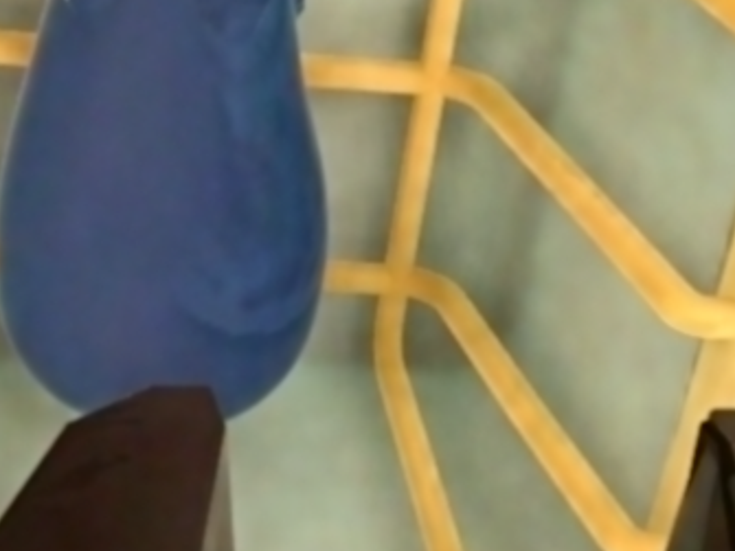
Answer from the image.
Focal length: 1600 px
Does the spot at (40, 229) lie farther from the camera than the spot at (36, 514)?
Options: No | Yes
Yes
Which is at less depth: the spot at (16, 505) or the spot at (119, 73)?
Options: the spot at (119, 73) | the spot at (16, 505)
the spot at (16, 505)
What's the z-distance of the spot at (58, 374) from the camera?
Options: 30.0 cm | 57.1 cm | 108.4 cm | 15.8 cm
15.8 cm
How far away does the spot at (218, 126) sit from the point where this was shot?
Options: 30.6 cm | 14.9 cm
14.9 cm
